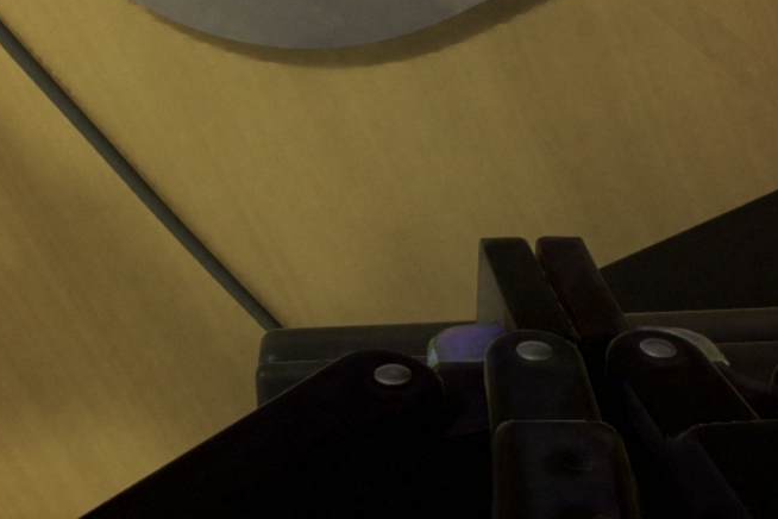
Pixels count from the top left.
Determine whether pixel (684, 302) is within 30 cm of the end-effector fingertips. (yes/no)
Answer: Yes.
